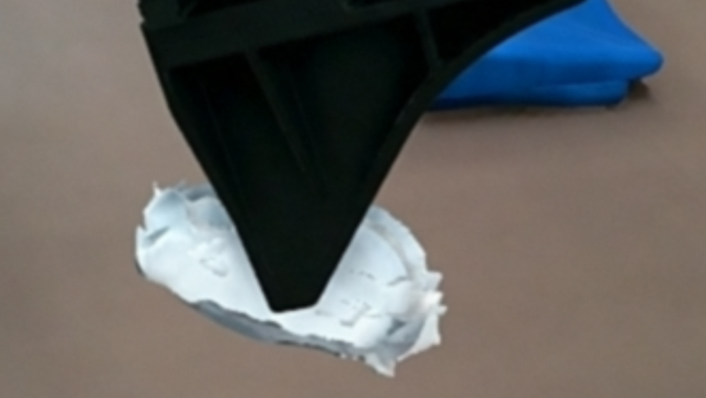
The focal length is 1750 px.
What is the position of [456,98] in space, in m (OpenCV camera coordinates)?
(0.048, -0.047, 0.826)

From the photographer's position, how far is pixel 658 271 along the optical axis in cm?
73.3

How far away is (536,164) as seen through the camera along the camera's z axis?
0.80m

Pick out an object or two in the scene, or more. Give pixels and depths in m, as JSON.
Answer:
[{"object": "white crumpled tissue", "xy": [358, 296], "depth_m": 0.438}]

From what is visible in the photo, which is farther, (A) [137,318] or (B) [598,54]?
(B) [598,54]

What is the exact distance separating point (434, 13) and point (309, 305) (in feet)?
0.28

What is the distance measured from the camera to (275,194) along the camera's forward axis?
0.42 meters

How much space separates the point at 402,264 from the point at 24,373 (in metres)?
0.23

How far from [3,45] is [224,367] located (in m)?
0.27

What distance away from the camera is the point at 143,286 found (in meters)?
0.68

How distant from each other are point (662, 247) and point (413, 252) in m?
0.33

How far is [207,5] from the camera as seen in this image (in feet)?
1.29

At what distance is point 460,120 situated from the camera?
2.722 feet

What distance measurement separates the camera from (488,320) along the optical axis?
2.259 feet

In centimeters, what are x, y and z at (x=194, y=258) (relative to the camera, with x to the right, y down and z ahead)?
(-4.0, 1.5, 43.9)

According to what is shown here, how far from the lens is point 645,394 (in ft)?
2.16

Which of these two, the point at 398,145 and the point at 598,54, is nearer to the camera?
the point at 398,145

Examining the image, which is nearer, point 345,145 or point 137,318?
point 345,145
